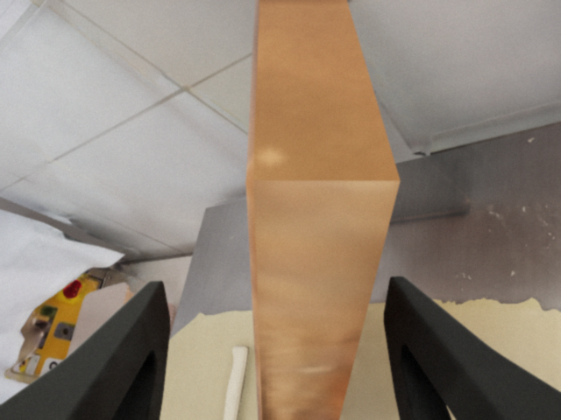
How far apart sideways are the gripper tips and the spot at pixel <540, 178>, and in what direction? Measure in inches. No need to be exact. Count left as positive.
-9

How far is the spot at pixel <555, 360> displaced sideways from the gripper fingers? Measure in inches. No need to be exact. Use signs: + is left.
-8

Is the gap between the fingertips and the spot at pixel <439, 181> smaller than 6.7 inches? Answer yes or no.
No.

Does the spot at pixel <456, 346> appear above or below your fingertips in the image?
Below.

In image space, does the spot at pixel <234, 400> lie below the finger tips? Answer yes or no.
Yes.

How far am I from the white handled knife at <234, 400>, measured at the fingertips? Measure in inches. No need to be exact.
17

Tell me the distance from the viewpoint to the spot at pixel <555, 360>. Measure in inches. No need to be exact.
13

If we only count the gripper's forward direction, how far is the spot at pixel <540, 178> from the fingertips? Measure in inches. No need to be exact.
10

